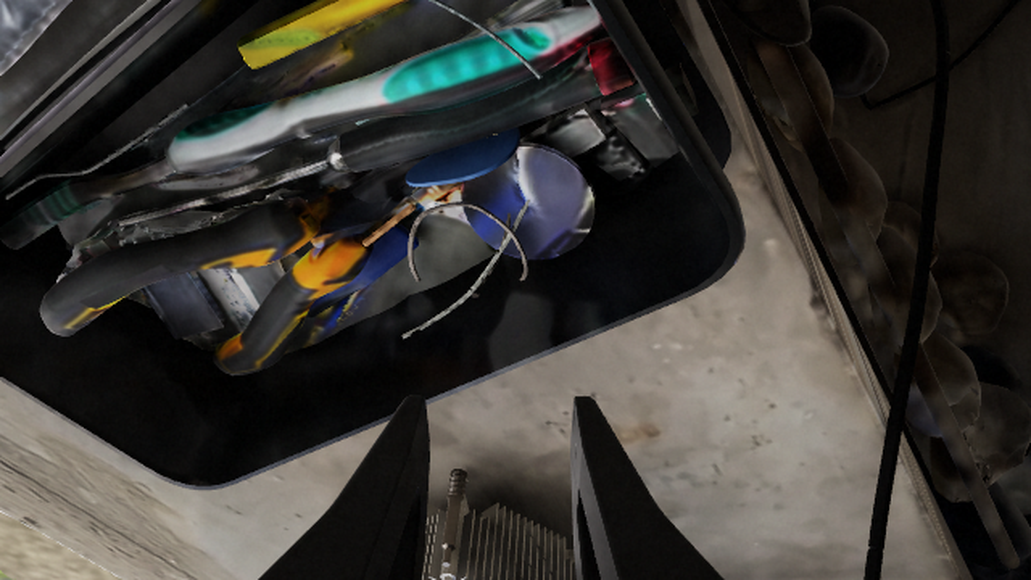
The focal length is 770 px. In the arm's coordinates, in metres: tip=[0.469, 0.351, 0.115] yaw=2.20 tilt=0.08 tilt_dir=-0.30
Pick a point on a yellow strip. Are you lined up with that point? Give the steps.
Yellow strip: pixel (295, 34)
Going straight down, the gripper lands at: (525, 168)
Gap right in the picture ≈ -0.053 m
Gap up in the picture ≈ 0.031 m
Picture right, in the arm's axes = (cos(yaw), sin(yaw)) = (cos(2.20), sin(2.20)) = (-0.589, 0.808)
Picture up, in the arm's axes = (-sin(yaw), cos(yaw)) = (-0.808, -0.589)
Move = gap right × picture right + gap up × picture up = -0.053 × (-0.589, 0.808) + 0.031 × (-0.808, -0.589) = (0.006, -0.061) m
Target = tip + move = (0.469, 0.351) + (0.006, -0.061) = (0.475, 0.290) m
Distance to move = √(0.006² + (-0.061)²) = 0.061 m
Lined up (within 0.02 m)? 0.061 ≥ 0.02, so no
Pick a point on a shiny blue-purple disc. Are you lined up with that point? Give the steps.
Shiny blue-purple disc: pixel (542, 227)
Going straight down, the gripper lands at: (525, 168)
Gap right in the picture ≈ 0.005 m
Gap up in the picture ≈ -0.019 m
Picture right, in the arm's axes = (cos(yaw), sin(yaw)) = (cos(2.20), sin(2.20)) = (-0.589, 0.808)
Picture up, in the arm's axes = (-sin(yaw), cos(yaw)) = (-0.808, -0.589)
Move = gap right × picture right + gap up × picture up = 0.005 × (-0.589, 0.808) + (-0.019) × (-0.808, -0.589) = (0.012, 0.015) m
Target = tip + move = (0.469, 0.351) + (0.012, 0.015) = (0.481, 0.366) m
Distance to move = √(0.012² + 0.015²) = 0.019 m
Lined up (within 0.02 m)? 0.019 < 0.02, so yes
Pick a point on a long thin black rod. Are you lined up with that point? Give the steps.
Long thin black rod: pixel (930, 208)
Going straight down, the gripper lands at: (525, 168)
Gap right in the picture ≈ 0.154 m
Gap up in the picture ≈ -0.072 m
Picture right, in the arm's axes = (cos(yaw), sin(yaw)) = (cos(2.20), sin(2.20)) = (-0.589, 0.808)
Picture up, in the arm's axes = (-sin(yaw), cos(yaw)) = (-0.808, -0.589)
Move = gap right × picture right + gap up × picture up = 0.154 × (-0.589, 0.808) + (-0.072) × (-0.808, -0.589) = (-0.033, 0.167) m
Target = tip + move = (0.469, 0.351) + (-0.033, 0.167) = (0.436, 0.518) m
Distance to move = √((-0.033)² + 0.167²) = 0.170 m
Lined up (within 0.02 m)? 0.170 ≥ 0.02, so no
